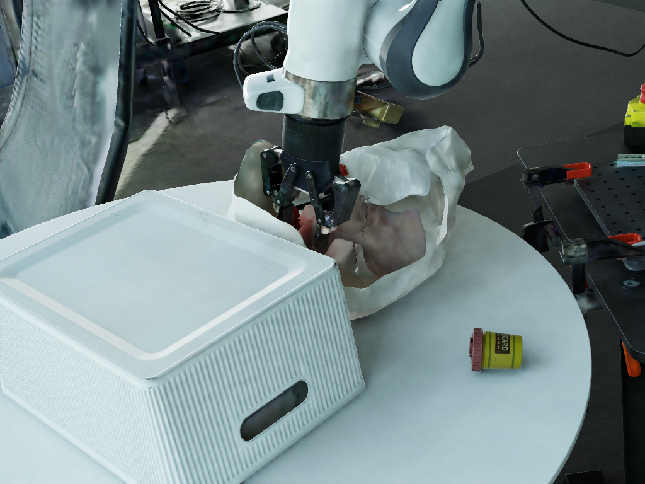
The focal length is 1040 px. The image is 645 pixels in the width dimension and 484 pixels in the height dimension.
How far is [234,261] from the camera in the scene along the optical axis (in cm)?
115.7

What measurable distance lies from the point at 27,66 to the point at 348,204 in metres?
1.584

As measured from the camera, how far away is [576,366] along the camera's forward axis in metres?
1.165

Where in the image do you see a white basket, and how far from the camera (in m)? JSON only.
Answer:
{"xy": [190, 360], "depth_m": 0.993}

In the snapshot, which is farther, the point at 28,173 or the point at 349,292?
the point at 28,173

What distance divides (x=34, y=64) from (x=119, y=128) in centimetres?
60.1

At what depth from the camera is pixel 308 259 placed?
44.40 inches

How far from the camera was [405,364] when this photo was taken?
1.211m

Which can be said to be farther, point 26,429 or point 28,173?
point 28,173

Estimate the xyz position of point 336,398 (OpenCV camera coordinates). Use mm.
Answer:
(15, 172, 1149)

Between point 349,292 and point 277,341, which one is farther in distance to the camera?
point 349,292

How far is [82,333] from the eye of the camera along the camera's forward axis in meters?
1.057

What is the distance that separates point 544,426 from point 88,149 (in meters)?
1.486

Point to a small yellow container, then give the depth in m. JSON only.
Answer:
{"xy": [483, 351], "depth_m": 1.156}

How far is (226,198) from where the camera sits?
5.477 feet

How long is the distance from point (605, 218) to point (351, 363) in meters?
0.453

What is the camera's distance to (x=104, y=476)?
110.6cm

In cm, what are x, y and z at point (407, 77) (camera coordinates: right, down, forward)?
(9.1, -17.8, 112.5)

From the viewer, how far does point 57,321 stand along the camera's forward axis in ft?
3.557
